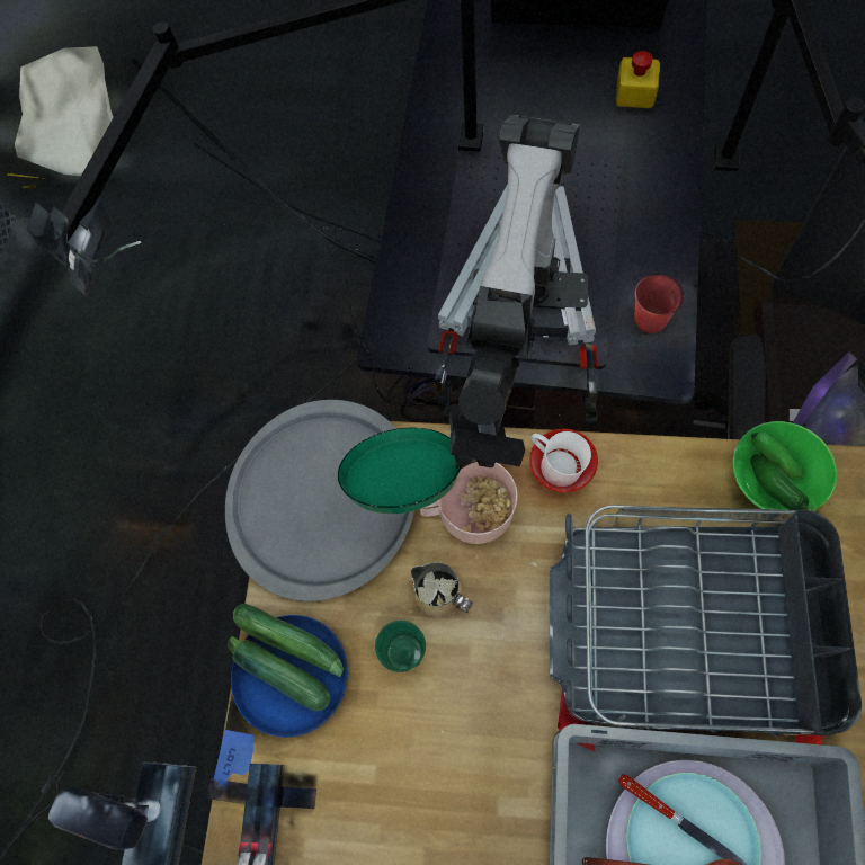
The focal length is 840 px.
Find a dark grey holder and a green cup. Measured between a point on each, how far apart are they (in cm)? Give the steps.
Dark grey holder: pixel (814, 544), depth: about 126.8 cm
Green cup: pixel (398, 636), depth: about 133.5 cm
Offset in the image plane: about 65.0 cm
Depth offset = 133.5 - 126.8 = 6.7 cm
Straight-line distance = sqrt(offset in the image plane^2 + depth offset^2) = sqrt(65.0^2 + 6.7^2) = 65.3 cm
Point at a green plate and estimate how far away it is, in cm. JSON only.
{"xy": [365, 472], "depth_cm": 125.6}
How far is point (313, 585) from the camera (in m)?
1.370
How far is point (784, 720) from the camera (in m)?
1.207
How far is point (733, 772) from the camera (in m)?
1.231
